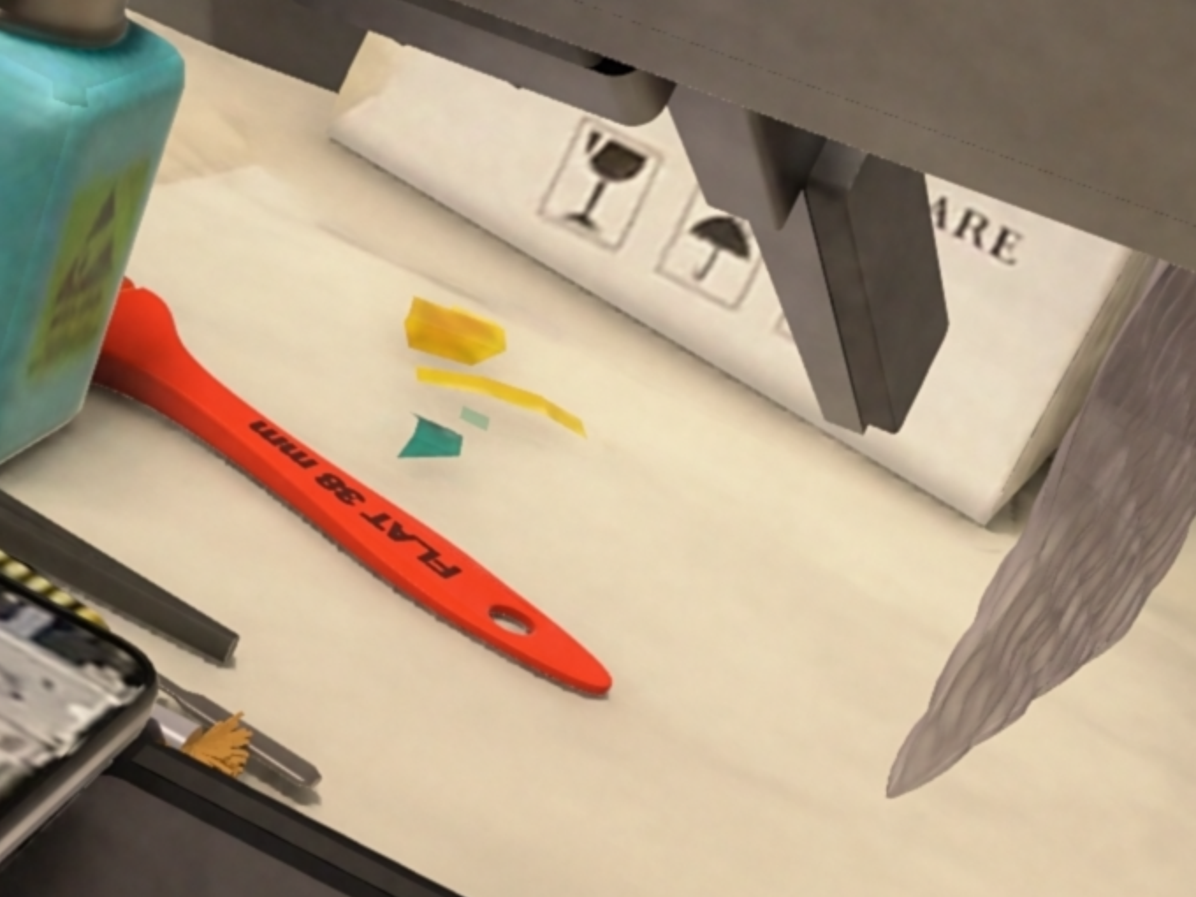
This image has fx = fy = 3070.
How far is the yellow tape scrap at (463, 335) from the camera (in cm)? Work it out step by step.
True size ≈ 2.2 cm
Opposite edges: (404, 318), (506, 348)
Apparent size = √((506 - 404)² + (348 - 318)²) = 106 px
Distance from the camera = focal length × true size / apparent size = 3070 × 2.2 / 106 = 63.7 cm
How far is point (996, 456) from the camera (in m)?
0.68
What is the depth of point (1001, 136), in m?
0.15
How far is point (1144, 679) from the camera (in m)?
0.66
